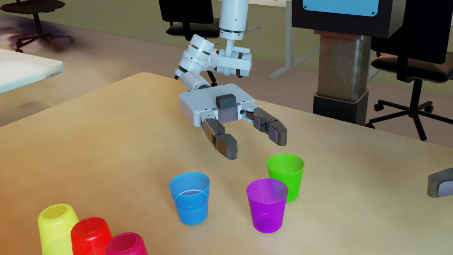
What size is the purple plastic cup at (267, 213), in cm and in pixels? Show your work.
Actual size ~ 10.4 cm
Endpoints: (267, 178), (267, 233)
Apparent size = 233 - 178 = 55 px
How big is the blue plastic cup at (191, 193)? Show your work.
Actual size ~ 10.2 cm
Endpoints: (185, 172), (201, 222)
Apparent size = sqrt((201 - 185)**2 + (222 - 172)**2) = 52 px
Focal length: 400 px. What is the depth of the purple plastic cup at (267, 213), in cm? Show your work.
Distance = focal length * actual size / apparent size = 400 * 10.4 / 55 = 75.6 cm
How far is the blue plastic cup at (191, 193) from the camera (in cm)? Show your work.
Distance = focal length * actual size / apparent size = 400 * 10.2 / 52 = 78.5 cm
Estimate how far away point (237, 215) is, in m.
0.814
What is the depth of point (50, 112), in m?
1.271
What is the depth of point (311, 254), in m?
0.717
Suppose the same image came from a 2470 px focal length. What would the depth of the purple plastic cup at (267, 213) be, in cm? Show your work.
Distance = focal length * actual size / apparent size = 2470 * 10.4 / 55 = 467.1 cm
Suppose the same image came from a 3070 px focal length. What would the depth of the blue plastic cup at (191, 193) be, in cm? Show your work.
Distance = focal length * actual size / apparent size = 3070 * 10.2 / 52 = 602.2 cm
